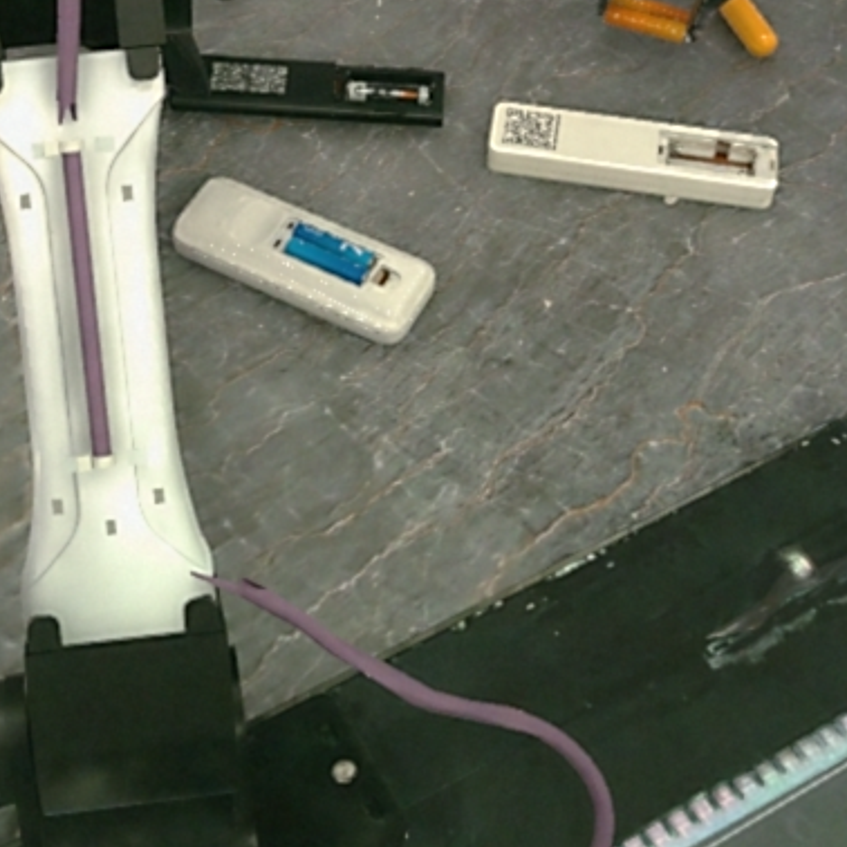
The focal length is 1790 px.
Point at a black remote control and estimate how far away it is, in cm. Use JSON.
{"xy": [249, 97], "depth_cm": 98.0}
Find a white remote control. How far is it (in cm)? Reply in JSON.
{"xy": [630, 169], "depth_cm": 93.7}
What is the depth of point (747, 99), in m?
0.995
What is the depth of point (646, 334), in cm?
89.0
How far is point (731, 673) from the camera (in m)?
0.769
